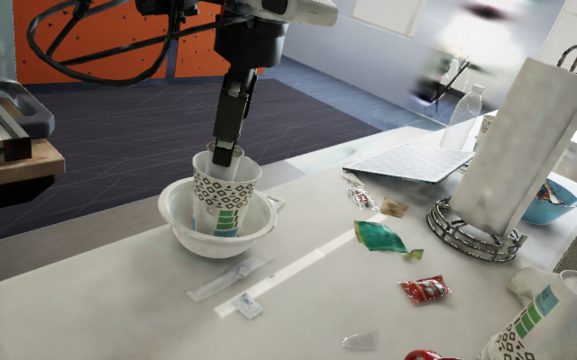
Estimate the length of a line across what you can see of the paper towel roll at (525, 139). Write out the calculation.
True size ~ 27.7 cm
Opposite edges: (478, 229), (564, 69)
Apparent size = sqrt((564 - 478)**2 + (229 - 69)**2) = 182 px
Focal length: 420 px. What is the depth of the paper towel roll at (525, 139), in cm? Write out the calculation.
Depth = focal length * true size / apparent size = 420 * 27.7 / 182 = 63.9 cm
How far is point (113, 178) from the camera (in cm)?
223.0
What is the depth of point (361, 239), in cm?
68.2
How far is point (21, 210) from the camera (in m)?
1.84
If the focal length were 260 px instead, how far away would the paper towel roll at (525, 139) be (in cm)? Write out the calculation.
Depth = focal length * true size / apparent size = 260 * 27.7 / 182 = 39.6 cm
